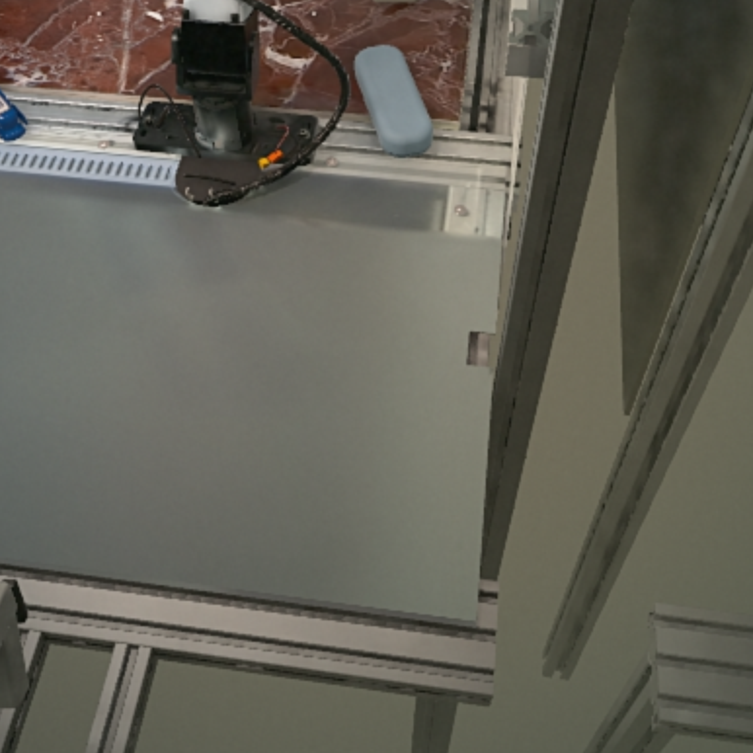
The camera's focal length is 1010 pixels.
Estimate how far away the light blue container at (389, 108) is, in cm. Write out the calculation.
Real size ≈ 6.0 cm
Edges: (368, 110), (418, 91)
Apparent size = √((418 - 368)² + (110 - 91)²) = 53 px
Distance = focal length · real size / apparent size = 1010 · 6.0 / 53 = 114.3 cm
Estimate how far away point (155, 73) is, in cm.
121.9
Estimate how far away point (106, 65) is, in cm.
123.0
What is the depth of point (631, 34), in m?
1.189
